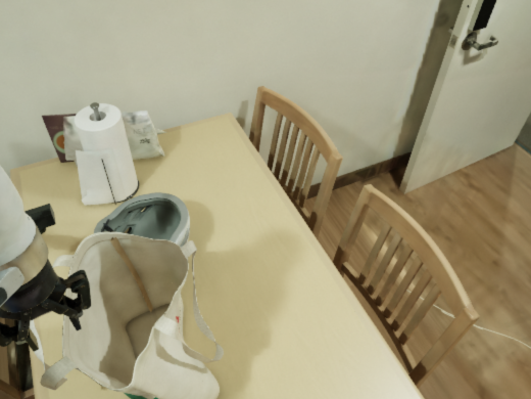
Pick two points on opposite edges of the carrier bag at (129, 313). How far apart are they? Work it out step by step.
True size ≈ 27.7 cm
Endpoints: (120, 391), (138, 236)
Size in pixels = sqrt((138 - 120)^2 + (391 - 236)^2) = 156 px
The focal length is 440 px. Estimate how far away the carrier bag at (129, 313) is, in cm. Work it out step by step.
Depth = focal length * true size / size in pixels = 440 * 27.7 / 156 = 78.1 cm
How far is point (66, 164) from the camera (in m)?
1.45
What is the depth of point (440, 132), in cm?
227.6
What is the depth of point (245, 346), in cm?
105.6
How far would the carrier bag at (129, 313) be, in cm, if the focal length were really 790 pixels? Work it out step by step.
Depth = focal length * true size / size in pixels = 790 * 27.7 / 156 = 140.3 cm
